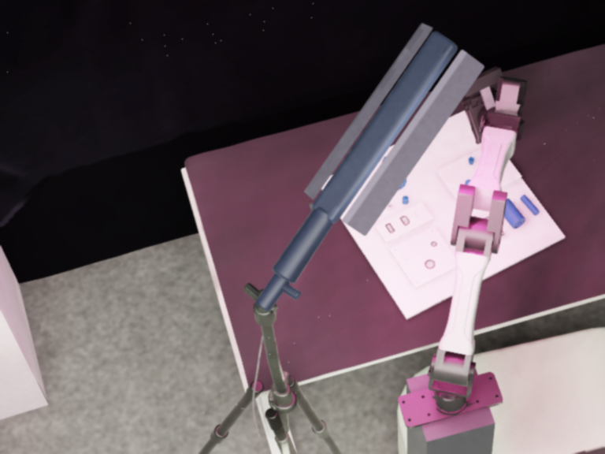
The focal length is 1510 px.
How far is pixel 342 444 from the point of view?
3.880 metres

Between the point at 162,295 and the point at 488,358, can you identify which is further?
the point at 162,295

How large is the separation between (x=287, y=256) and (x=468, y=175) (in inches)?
30.18

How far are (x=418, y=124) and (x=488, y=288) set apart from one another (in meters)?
0.633

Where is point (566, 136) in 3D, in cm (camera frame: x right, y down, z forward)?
(57.7, -19.7, 329.5)

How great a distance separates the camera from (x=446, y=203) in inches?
126.77

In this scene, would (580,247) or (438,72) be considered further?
(580,247)

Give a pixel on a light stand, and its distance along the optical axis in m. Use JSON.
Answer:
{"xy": [356, 163], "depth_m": 2.575}

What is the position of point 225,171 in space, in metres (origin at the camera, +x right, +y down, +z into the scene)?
(-0.168, -0.122, 3.307)

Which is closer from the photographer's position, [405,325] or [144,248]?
[405,325]

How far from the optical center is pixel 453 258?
10.300ft

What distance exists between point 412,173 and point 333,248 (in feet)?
0.811

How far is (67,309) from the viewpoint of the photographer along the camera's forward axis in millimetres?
4137

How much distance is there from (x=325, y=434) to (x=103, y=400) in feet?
3.096

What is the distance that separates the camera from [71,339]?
4.089 m

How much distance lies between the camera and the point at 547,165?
326.1cm

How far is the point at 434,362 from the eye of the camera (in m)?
2.899

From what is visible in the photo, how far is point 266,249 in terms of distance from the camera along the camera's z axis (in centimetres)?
319.8
